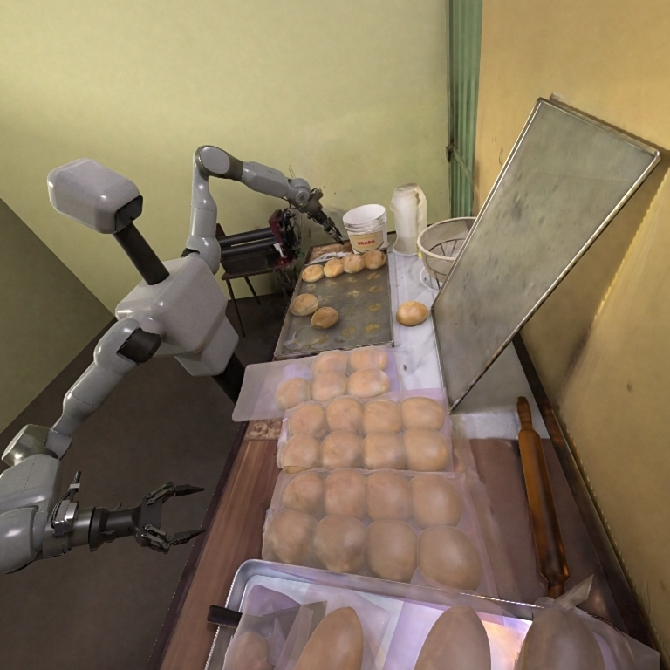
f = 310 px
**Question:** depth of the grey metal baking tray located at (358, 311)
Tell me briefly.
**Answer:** Depth: 1260 mm.

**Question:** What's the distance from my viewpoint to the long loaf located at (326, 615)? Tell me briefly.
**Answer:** Roughly 557 mm.

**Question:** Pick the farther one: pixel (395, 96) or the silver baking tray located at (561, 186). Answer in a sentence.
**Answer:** Pixel (395, 96) is further away.

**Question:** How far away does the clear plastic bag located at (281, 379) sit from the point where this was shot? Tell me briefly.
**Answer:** 1039 mm, roughly.

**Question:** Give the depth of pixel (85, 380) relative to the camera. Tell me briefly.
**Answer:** About 804 mm from the camera.

